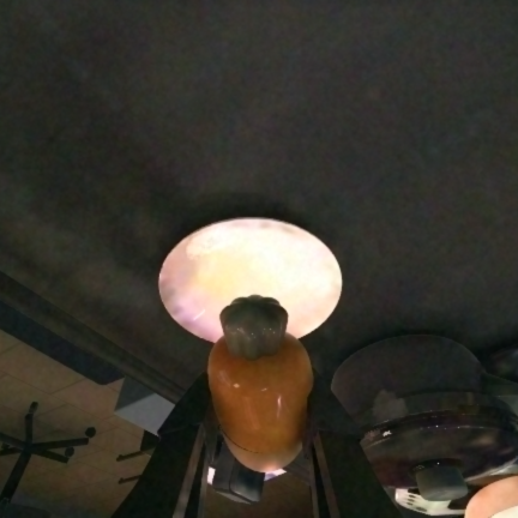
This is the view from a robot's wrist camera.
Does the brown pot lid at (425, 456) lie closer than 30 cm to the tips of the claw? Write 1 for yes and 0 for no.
1
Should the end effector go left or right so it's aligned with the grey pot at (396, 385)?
right
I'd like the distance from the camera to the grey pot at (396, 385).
20.4 cm
